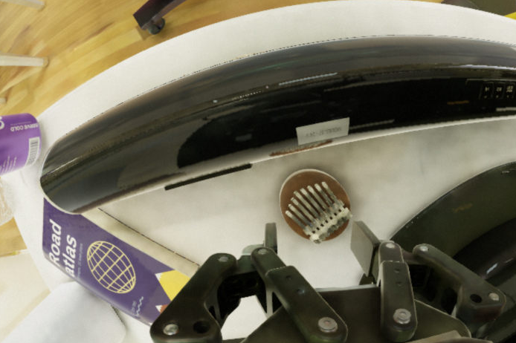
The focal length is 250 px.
Only counting the approach direction, pixel column 372, row 217 is forward of the fingertip plane by 2 inches.
The approach depth from the fingertips to pixel column 207, row 222 is about 2 inches.
Relative to the jaws, the side-to-side position of pixel column 87, row 275 is 9 inches to the left.
For the jaws to point directly at pixel column 87, row 275, the camera frame direction is down.
Horizontally, pixel column 372, row 217 is offset from the gripper to the right.
Pixel column 207, row 222 is positioned to the gripper's left.
